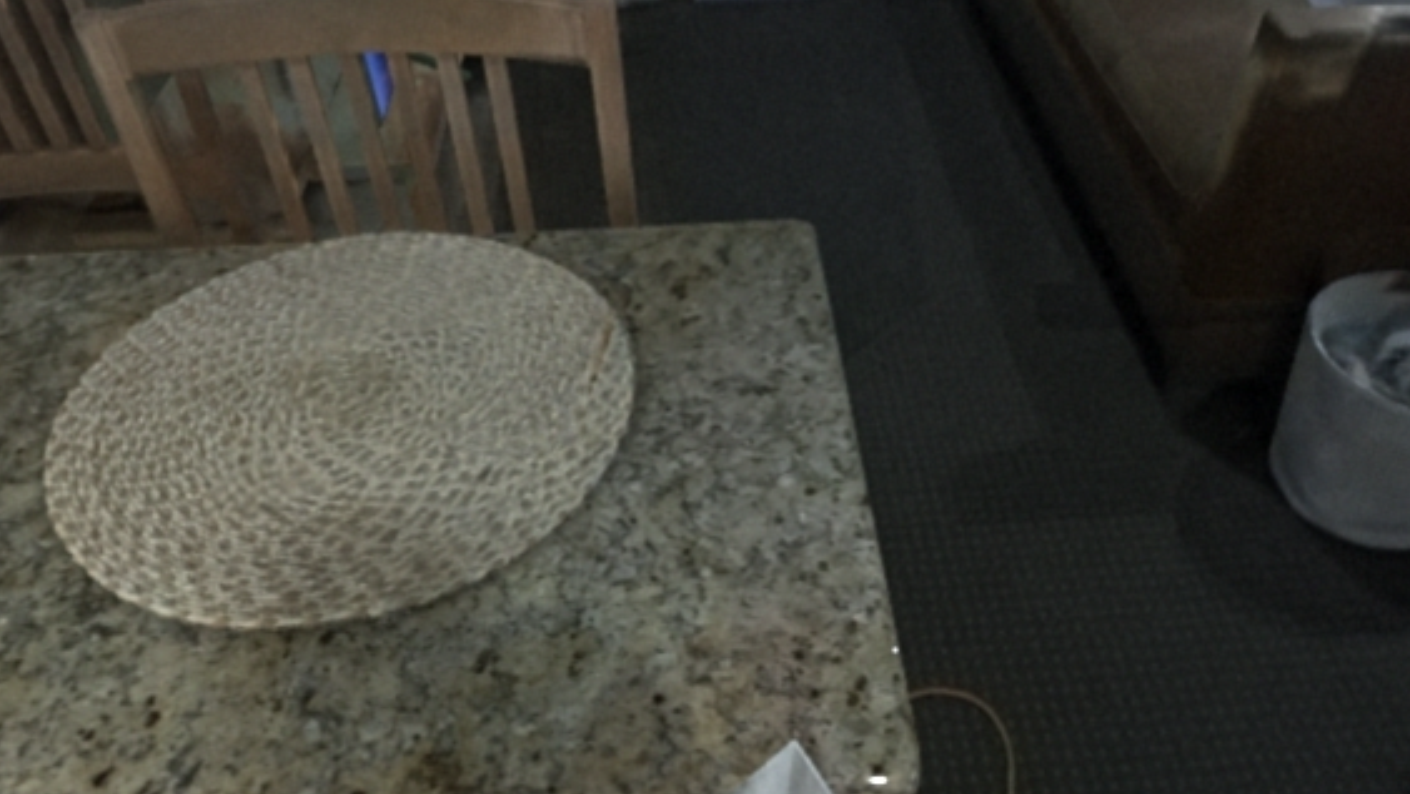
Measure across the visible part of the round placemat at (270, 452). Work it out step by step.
Physical span: about 37.3 cm
Endpoints: (52, 520), (630, 342)
Apparent span = sqrt((630 - 52)^2 + (520 - 342)^2) = 605 px
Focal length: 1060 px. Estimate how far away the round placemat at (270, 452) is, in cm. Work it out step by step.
Depth = focal length * physical span / apparent span = 1060 * 37.3 / 605 = 65.4 cm
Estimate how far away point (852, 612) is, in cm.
59.6
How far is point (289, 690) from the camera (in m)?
0.563
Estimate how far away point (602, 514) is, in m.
0.646
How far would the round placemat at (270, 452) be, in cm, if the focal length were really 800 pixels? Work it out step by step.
Depth = focal length * physical span / apparent span = 800 * 37.3 / 605 = 49.3 cm
